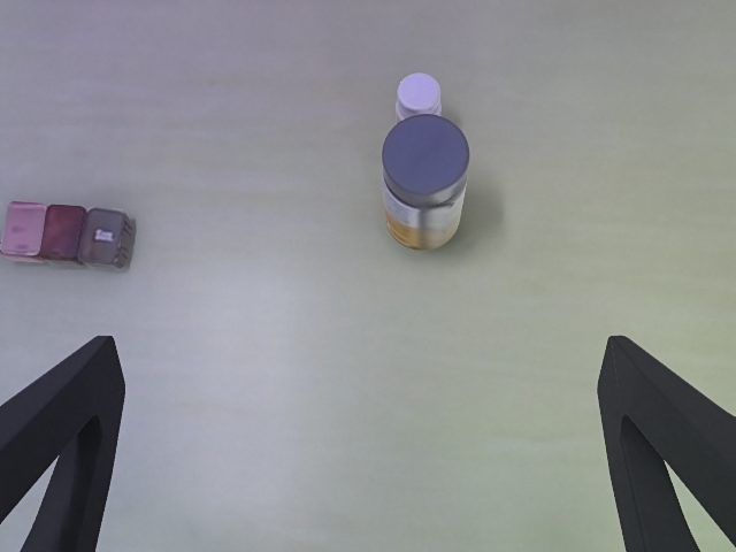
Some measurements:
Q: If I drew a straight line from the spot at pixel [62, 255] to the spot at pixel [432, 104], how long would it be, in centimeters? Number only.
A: 27.6
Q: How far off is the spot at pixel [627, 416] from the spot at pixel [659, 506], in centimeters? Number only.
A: 1.5
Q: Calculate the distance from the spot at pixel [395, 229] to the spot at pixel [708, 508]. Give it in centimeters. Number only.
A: 46.0
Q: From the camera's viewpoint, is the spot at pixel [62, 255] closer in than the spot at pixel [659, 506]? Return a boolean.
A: false
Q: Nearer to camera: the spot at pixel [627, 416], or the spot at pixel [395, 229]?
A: spot at pixel [627, 416]
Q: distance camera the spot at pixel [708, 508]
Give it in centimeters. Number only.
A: 11.0
